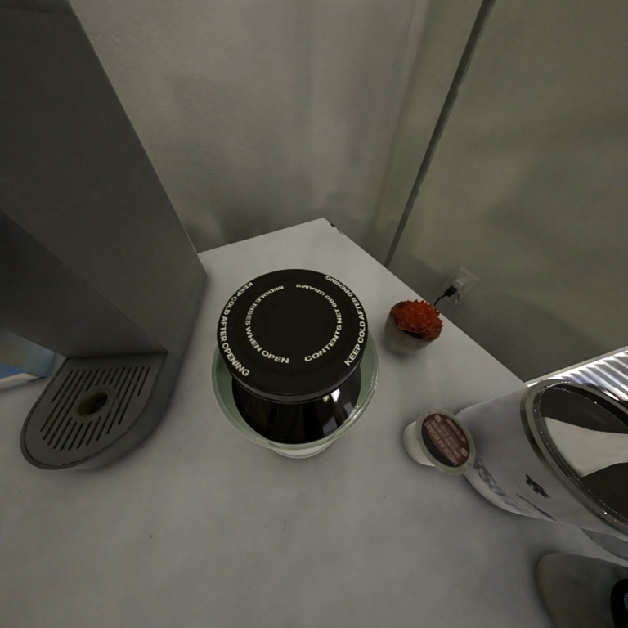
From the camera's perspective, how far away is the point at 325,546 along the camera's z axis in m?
0.17

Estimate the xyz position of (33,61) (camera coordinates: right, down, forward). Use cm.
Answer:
(-16.4, -14.8, 11.8)

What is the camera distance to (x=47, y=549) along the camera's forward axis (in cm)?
16.1

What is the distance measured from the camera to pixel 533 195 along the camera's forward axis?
44.6 cm

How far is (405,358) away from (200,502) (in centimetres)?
26.6

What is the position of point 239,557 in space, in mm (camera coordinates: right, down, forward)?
(-60, 195, 162)

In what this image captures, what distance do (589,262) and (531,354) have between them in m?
0.27

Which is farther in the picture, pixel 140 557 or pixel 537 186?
pixel 537 186

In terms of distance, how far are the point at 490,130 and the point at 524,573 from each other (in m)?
0.74

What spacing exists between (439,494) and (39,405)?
15.34 inches

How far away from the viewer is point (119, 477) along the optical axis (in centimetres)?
18.8

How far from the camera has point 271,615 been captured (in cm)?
14.6

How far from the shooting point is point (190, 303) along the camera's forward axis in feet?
0.93

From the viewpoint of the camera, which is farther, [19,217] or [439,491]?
[439,491]

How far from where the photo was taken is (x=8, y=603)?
0.14 m

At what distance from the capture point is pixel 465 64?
0.26 meters

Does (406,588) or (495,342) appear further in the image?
(495,342)
